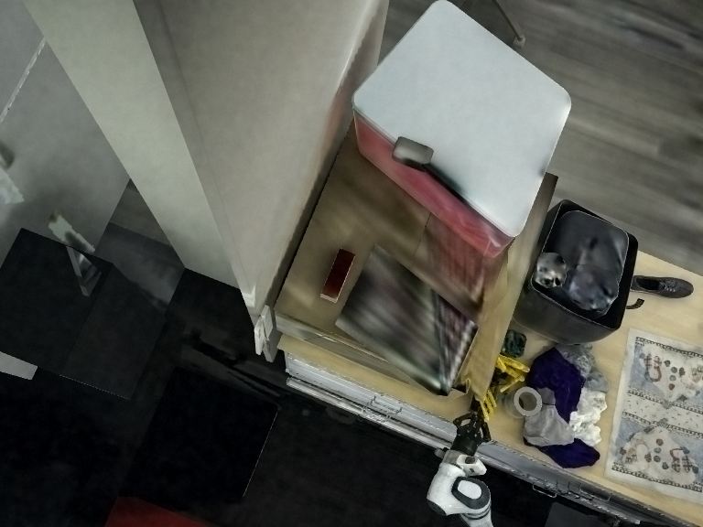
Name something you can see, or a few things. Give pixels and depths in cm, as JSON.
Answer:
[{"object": "dark grey rectangle", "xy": [416, 314], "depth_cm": 231.8}, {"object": "purple cloth", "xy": [560, 388], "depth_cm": 252.7}, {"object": "lidded storage bin", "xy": [410, 117], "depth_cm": 214.4}, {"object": "grey shirt", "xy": [548, 430], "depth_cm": 250.7}, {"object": "box", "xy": [443, 255], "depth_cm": 237.2}, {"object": "dark grey shoe", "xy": [677, 285], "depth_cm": 269.7}]

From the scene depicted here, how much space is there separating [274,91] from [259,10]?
0.966ft

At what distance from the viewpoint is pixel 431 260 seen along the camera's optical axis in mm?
2367

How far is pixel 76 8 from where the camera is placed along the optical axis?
1.420m

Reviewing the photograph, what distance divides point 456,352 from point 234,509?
149.0 cm

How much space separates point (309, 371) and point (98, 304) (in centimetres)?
76.0

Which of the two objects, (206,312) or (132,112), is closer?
(132,112)

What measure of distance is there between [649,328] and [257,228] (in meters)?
1.593

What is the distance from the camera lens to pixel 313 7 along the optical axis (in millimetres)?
1425

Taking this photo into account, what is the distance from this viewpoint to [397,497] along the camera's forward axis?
3342 millimetres

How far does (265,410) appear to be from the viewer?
3.338 metres

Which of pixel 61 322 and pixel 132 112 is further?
pixel 61 322

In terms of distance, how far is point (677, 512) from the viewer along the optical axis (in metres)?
2.553

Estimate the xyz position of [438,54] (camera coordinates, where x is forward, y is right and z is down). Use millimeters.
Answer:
(2196, 242, -586)

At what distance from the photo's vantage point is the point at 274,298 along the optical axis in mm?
2566

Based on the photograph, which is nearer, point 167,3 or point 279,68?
point 167,3

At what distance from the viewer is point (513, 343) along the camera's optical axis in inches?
102.29

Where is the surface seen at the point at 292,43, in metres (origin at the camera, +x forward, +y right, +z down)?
(1.366, -0.103, -0.384)
